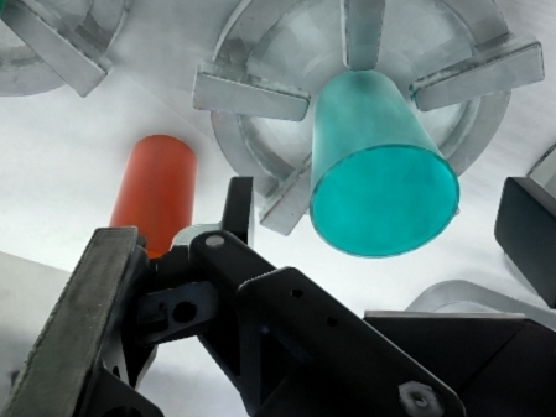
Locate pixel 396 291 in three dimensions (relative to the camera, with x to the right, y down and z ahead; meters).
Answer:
(0.074, 0.051, 0.316)

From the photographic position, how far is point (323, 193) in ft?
0.634

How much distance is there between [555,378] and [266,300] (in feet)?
0.154

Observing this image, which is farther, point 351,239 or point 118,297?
point 351,239

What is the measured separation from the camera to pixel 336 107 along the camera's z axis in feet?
0.613

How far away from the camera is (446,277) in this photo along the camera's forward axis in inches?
12.13

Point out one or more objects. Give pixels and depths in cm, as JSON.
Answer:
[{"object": "turquoise cup", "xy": [382, 160], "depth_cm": 21.7}]

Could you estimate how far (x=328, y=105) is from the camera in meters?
0.193

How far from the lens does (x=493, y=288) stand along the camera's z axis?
31.5 cm

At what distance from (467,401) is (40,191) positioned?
246 millimetres

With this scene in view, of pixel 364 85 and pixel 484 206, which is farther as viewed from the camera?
pixel 484 206

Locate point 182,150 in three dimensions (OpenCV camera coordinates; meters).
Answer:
(-0.046, -0.028, 0.237)

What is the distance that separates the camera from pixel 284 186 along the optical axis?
0.237 metres

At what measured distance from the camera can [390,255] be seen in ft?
0.598

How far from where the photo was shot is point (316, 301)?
87mm

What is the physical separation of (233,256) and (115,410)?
4.3cm

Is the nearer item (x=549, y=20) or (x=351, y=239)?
(x=351, y=239)

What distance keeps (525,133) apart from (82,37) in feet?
0.669
